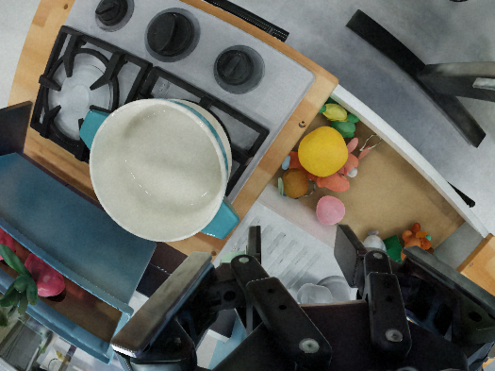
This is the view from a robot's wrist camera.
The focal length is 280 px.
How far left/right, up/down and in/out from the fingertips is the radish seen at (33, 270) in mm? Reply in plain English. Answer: 224 millimetres to the left, 43 millimetres down and 17 millimetres forward, gripper frame.
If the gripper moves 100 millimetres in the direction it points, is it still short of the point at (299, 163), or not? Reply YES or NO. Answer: YES.
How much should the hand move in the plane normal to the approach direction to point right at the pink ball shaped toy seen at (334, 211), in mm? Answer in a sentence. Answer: To center the pink ball shaped toy seen at (334, 211) on the tool axis, the gripper moves 89 millimetres to the right and 59 millimetres down.
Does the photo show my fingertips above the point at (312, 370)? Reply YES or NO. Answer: YES.
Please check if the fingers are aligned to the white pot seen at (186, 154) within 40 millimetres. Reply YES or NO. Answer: NO.
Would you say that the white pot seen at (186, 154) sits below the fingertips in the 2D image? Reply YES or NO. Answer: NO.
